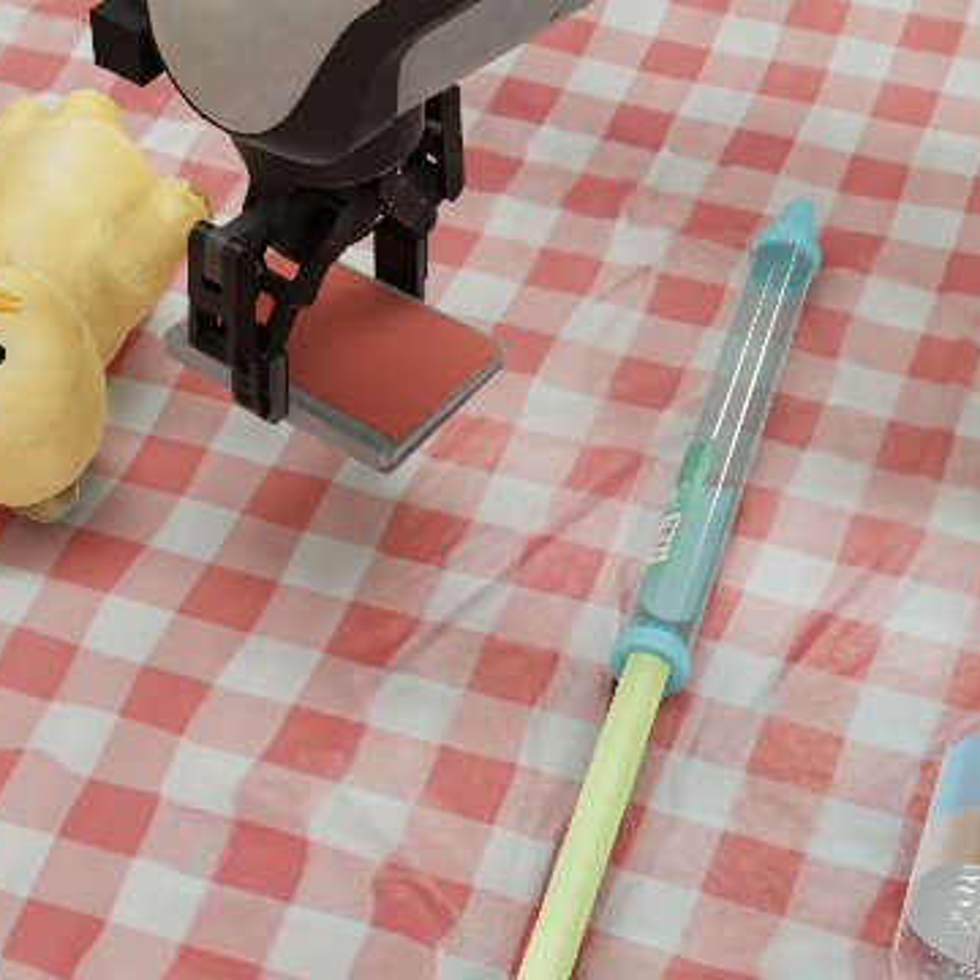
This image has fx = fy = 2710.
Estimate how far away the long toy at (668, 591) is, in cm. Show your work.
Physical size ≈ 2.8 cm
Opposite edges: (639, 582), (705, 604)
Size in the image = √((705 − 639)² + (604 − 582)²) = 70 px
Distance from the camera = focal length × physical size / size in the image = 2710 × 2.8 / 70 = 108.4 cm
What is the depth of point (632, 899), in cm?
102.2
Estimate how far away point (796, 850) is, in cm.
103.5
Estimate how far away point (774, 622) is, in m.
1.119
